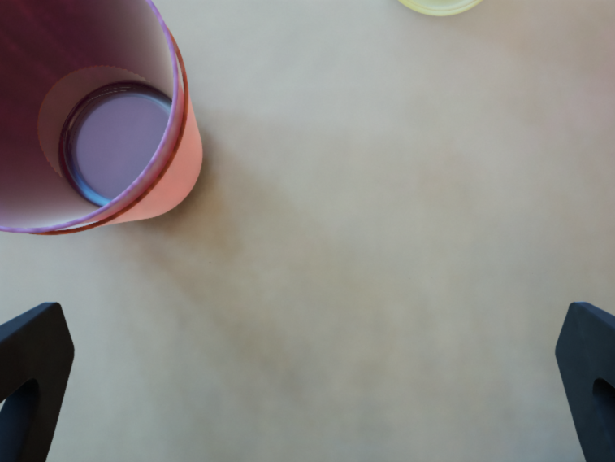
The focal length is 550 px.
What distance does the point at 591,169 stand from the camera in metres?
0.243

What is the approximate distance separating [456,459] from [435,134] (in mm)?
141

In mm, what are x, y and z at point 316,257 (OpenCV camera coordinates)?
(4, 12, 241)

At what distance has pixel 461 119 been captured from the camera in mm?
244

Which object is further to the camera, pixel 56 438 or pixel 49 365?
pixel 56 438

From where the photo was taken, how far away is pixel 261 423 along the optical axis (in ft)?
0.775

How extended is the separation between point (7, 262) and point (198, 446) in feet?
0.378

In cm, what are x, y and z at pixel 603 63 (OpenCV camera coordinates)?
(13.2, -7.5, 24.6)

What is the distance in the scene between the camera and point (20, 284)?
240mm

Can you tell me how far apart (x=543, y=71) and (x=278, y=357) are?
17.2 centimetres

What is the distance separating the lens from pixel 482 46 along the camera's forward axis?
24.6cm

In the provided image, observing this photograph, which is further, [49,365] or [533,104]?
[533,104]

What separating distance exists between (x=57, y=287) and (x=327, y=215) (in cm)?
12.2

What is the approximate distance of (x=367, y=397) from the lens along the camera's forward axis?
0.237m

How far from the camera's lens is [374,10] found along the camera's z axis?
0.811 ft

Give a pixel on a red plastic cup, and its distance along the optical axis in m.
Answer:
(163, 197), 0.190 m

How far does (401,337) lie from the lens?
0.783ft
